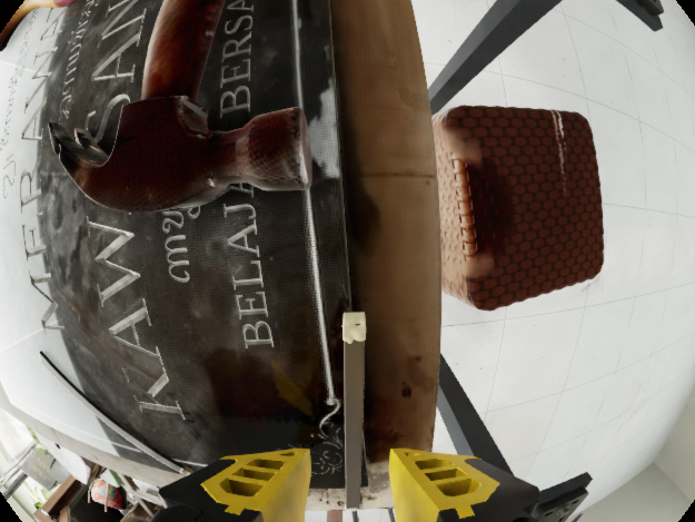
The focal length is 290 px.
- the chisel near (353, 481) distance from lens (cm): 11.9
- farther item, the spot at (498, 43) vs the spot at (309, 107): spot at (498, 43)
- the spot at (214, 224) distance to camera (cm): 9.9
